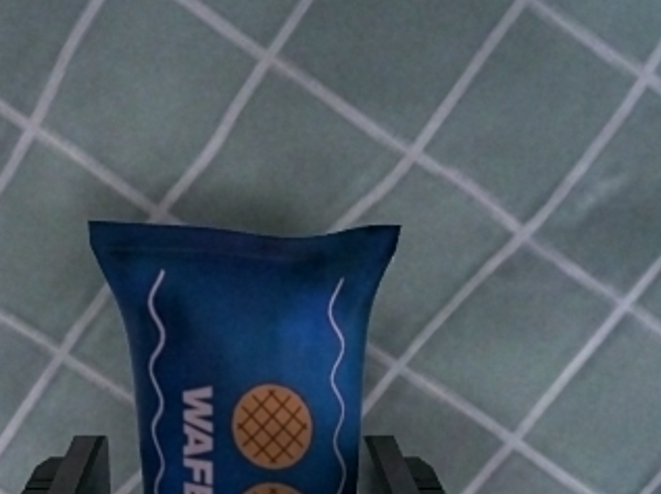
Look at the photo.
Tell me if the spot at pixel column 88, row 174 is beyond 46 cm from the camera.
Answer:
no
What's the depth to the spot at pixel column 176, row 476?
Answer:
17.2 cm
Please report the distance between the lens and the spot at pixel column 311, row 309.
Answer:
17.1 cm
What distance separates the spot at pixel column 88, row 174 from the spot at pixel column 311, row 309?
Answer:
8.4 cm
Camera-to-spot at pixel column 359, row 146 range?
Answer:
23.2 cm
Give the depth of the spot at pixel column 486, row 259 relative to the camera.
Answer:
23.5 cm
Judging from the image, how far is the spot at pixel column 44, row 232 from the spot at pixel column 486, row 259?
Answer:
11.5 cm
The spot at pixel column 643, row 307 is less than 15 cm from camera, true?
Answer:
no
